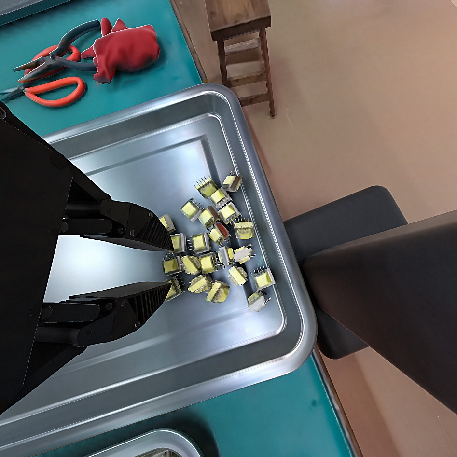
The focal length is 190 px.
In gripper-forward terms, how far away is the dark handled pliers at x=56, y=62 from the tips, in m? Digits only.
0.01
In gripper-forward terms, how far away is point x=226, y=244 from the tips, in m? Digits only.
0.02
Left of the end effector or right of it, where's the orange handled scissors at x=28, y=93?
left
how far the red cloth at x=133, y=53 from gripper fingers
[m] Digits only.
0.26
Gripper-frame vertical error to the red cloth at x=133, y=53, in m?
0.25 up
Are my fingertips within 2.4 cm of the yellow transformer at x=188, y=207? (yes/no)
no
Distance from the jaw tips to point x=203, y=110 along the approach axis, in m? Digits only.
0.02
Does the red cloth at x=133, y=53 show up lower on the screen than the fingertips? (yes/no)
no
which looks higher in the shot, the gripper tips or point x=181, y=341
the gripper tips
